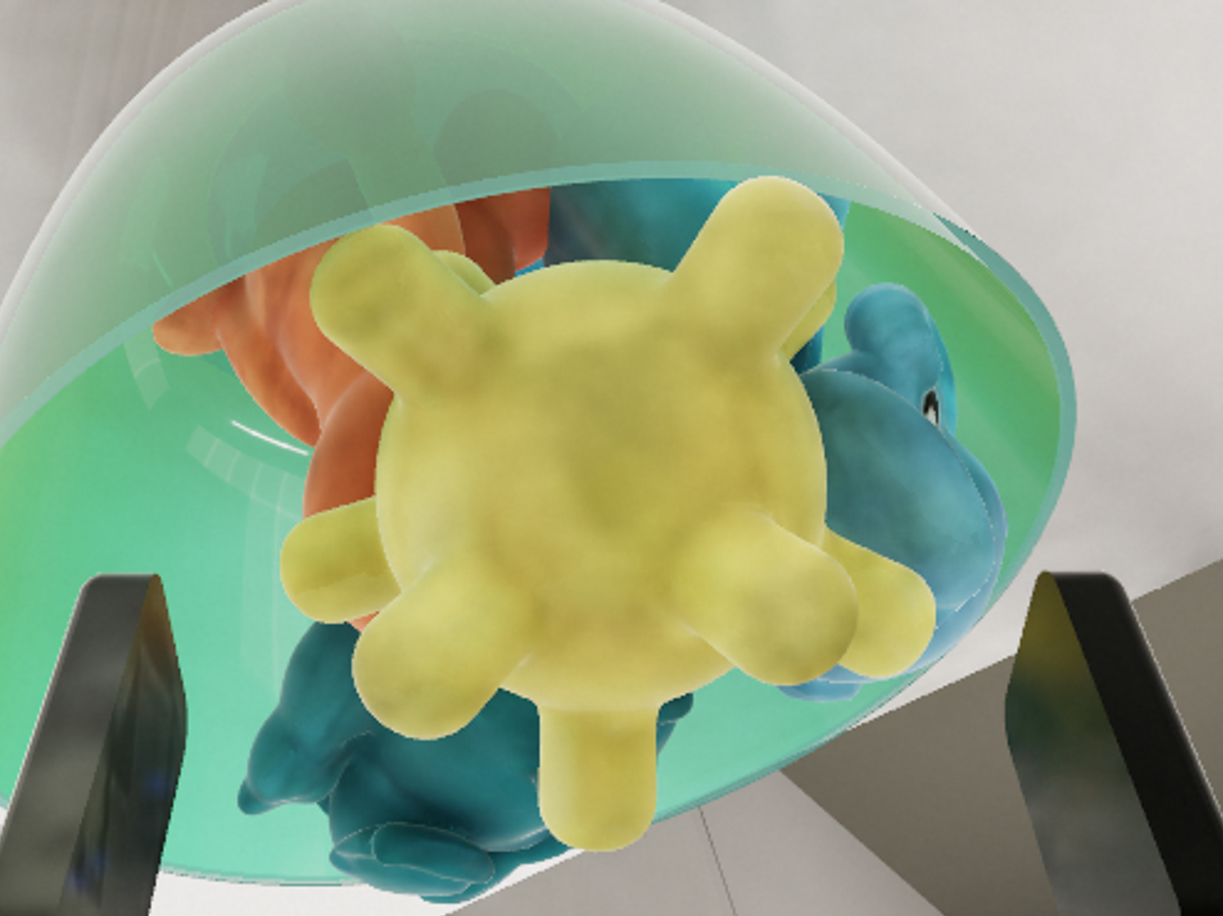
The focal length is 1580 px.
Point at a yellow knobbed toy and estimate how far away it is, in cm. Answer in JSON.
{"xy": [605, 496], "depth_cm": 14.7}
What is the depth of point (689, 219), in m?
0.22
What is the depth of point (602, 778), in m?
0.17
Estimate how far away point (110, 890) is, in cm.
12.2
